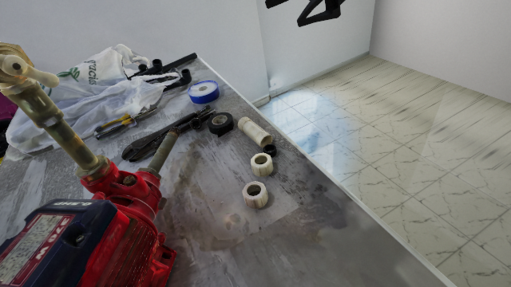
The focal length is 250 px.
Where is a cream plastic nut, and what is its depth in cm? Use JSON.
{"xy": [252, 203], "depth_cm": 39.1}
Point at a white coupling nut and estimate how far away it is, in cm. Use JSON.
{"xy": [268, 165], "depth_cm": 43.7}
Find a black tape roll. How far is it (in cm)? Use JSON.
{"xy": [229, 123], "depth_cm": 55.5}
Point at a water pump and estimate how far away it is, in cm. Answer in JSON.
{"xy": [93, 233], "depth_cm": 25.1}
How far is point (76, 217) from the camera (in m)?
0.250
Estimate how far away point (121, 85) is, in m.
0.692
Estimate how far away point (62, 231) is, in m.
0.239
